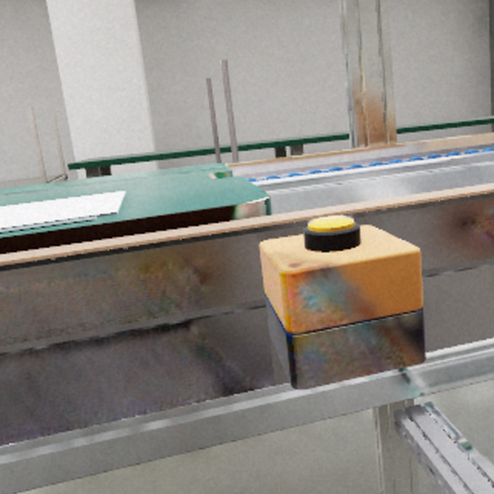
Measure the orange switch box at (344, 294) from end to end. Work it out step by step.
Real span ~ 8.3 cm
Edge pixels: (335, 215), (354, 378)
Apparent span = sqrt((354 - 335)**2 + (378 - 215)**2) = 164 px
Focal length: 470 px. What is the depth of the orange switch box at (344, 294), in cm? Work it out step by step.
Distance from the camera = focal length * real span / apparent span = 470 * 8.3 / 164 = 23.8 cm
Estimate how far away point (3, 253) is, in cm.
28.9
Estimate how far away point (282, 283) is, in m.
0.22
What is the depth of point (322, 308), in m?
0.22
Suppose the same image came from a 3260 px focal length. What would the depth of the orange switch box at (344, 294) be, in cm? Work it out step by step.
Distance from the camera = focal length * real span / apparent span = 3260 * 8.3 / 164 = 165.0 cm
